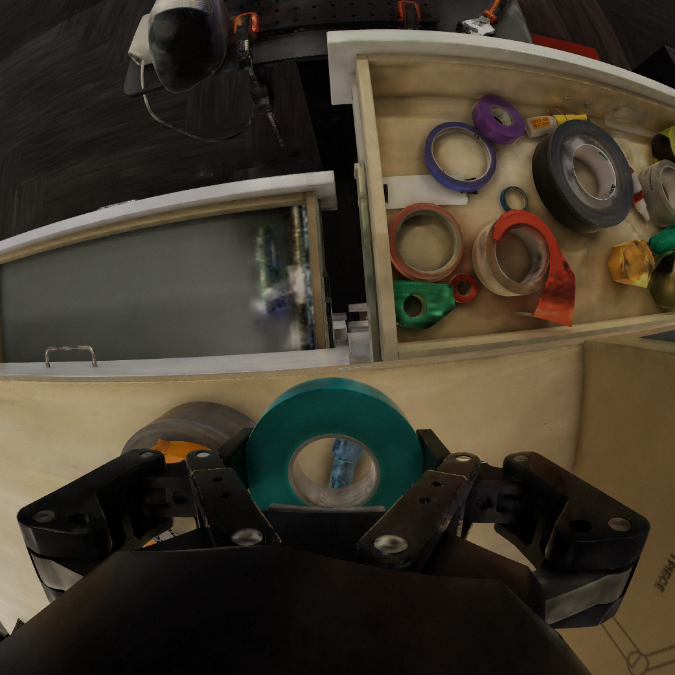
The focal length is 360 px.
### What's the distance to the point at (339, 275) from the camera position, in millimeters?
1116 mm

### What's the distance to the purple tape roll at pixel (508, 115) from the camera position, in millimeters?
359 mm

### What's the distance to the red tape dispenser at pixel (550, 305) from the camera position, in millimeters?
349 mm

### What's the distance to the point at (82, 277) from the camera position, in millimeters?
500 mm

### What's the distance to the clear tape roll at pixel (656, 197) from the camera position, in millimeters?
343 mm

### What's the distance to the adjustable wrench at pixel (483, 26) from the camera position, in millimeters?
315 mm

